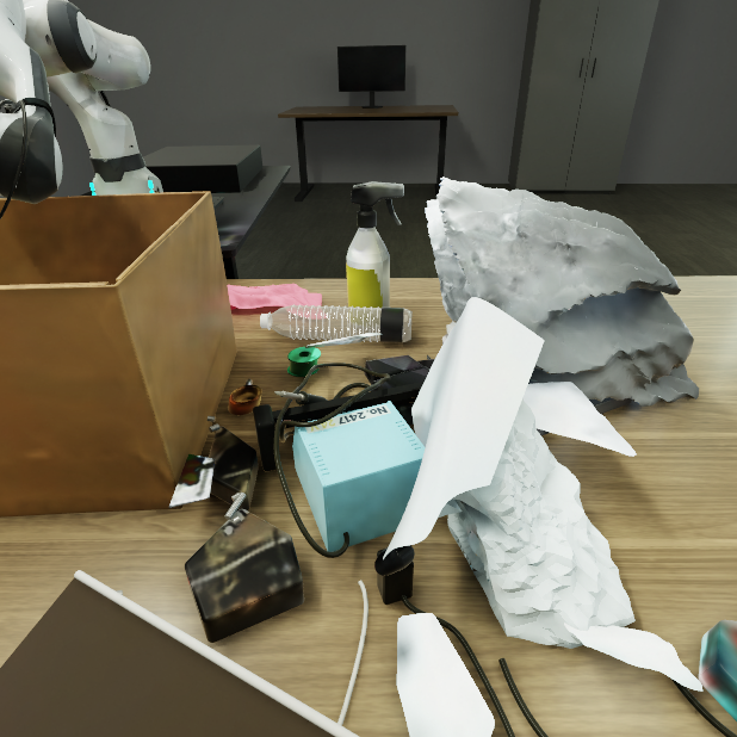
**Does the clear plastic water bottle located at x=376, y=322 lie farther from the camera than the crumpled packing paper located at x=511, y=558?**
yes

**Figure out whether the point at x=265, y=290 or the point at x=624, y=613 is nearer the camera. Reply in plain English.**
The point at x=624, y=613 is closer to the camera.

**What's the distance from my viewpoint to the black cable located at x=539, y=731 (inches)? Roughly is fine. Reply in plain English.**
I'd say 14 inches.

